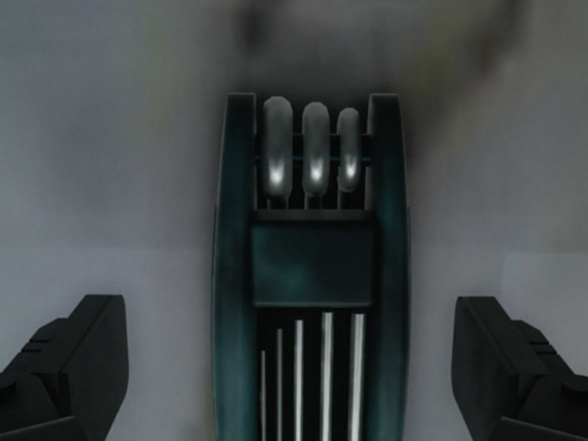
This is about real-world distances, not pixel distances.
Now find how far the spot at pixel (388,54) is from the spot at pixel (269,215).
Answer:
Approx. 44 millimeters
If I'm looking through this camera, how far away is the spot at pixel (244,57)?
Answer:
Approx. 159 millimeters
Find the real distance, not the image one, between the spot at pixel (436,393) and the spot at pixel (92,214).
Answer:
Approx. 92 millimeters
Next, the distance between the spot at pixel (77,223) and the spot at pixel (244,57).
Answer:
Approx. 53 millimeters
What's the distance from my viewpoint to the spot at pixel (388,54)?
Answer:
Approx. 159 millimeters
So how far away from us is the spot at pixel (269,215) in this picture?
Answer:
Approx. 148 millimeters
